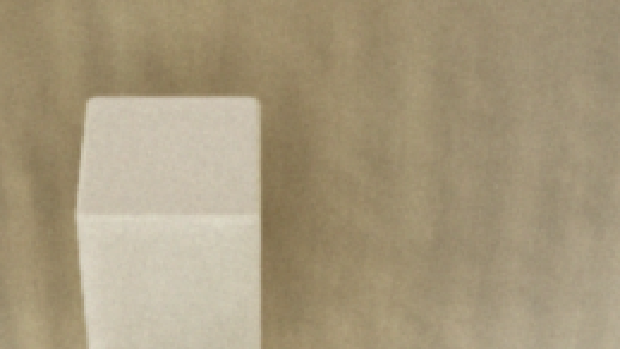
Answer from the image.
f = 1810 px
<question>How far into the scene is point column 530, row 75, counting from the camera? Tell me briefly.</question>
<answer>12.8 centimeters.</answer>
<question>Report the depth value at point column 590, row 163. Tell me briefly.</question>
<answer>Maybe 13.4 centimeters.</answer>
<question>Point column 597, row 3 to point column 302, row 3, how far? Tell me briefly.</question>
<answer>About 2.0 centimeters apart.</answer>
